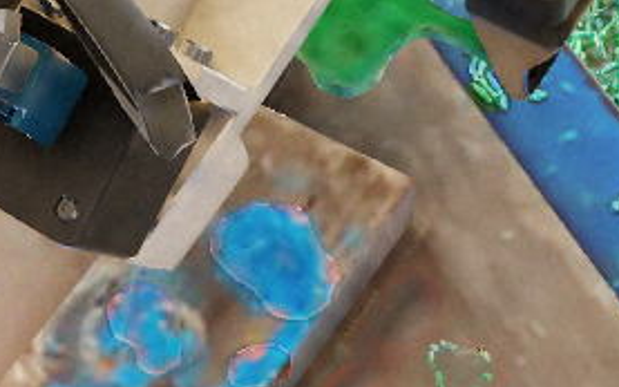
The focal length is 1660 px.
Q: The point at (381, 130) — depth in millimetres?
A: About 437 millimeters
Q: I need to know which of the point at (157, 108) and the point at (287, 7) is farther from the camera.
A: The point at (287, 7)
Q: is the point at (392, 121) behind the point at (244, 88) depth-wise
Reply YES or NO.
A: YES
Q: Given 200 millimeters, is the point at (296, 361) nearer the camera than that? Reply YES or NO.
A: NO
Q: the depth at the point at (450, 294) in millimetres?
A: About 413 millimeters
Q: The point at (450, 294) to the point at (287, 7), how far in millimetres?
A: About 160 millimeters
